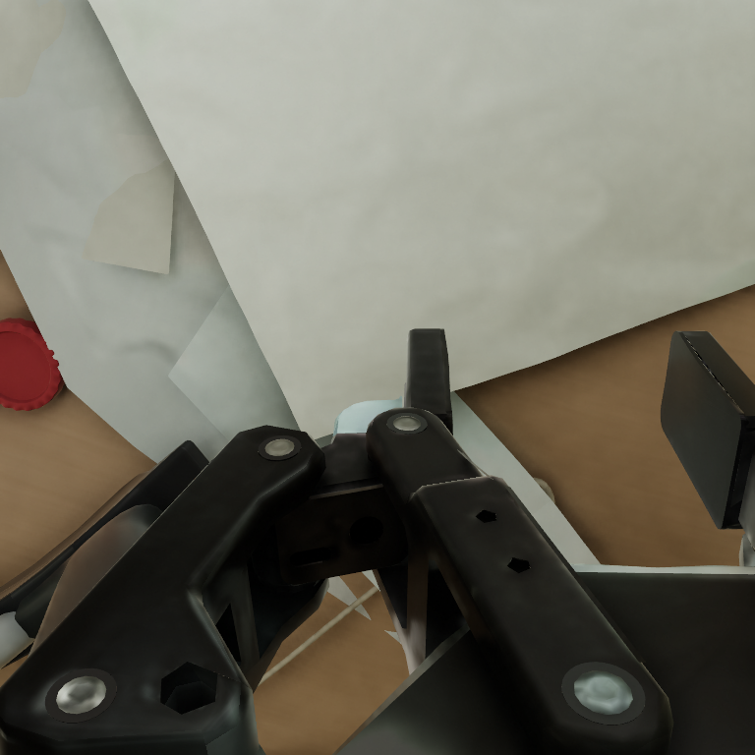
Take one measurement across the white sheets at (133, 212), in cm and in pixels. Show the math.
True size ≈ 3.0 cm
Opposite edges: (124, 266), (141, 173)
Apparent size = sqrt((141 - 124)^2 + (266 - 173)^2) = 95 px
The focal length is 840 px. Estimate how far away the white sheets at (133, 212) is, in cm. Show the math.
Distance = focal length * true size / apparent size = 840 * 3.0 / 95 = 26.5 cm
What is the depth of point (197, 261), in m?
0.27
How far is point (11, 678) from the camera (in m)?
0.08
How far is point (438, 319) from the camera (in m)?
0.25
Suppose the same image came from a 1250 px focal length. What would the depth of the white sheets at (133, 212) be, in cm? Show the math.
Distance = focal length * true size / apparent size = 1250 * 3.0 / 95 = 39.5 cm
